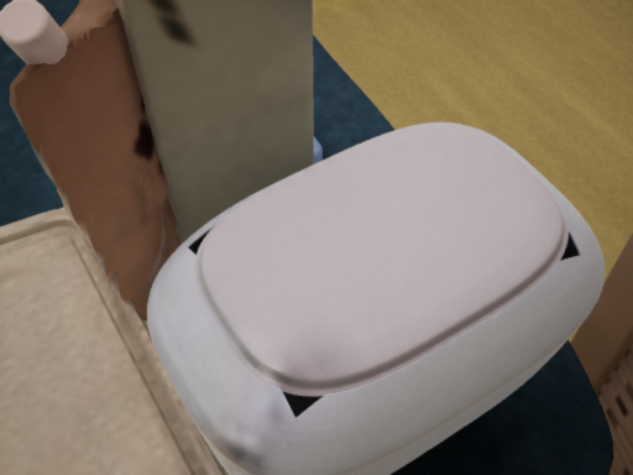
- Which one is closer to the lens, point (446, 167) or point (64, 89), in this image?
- It's point (64, 89).
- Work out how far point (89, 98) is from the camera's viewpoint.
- The depth is 24.3 centimetres.
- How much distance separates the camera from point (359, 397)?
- Roughly 22.9 centimetres from the viewpoint.
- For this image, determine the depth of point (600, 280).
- Close to 27.4 centimetres.
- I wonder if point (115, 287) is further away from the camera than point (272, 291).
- yes
